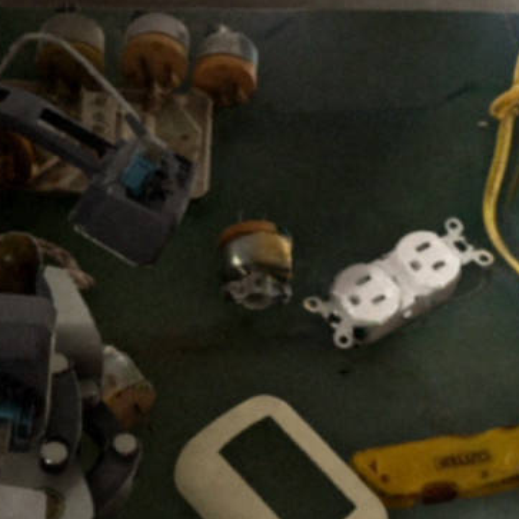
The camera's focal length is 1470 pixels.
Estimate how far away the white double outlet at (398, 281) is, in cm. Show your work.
Actual size ≈ 3.6 cm
Edges: (383, 254), (418, 315)
Size in the image = √((418 − 383)² + (315 − 254)²) = 70 px
Depth = focal length × actual size ÷ size in the image = 1470 × 3.6 ÷ 70 = 75.6 cm
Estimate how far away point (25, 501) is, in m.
0.451
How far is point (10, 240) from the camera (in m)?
0.501
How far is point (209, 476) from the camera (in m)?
0.653
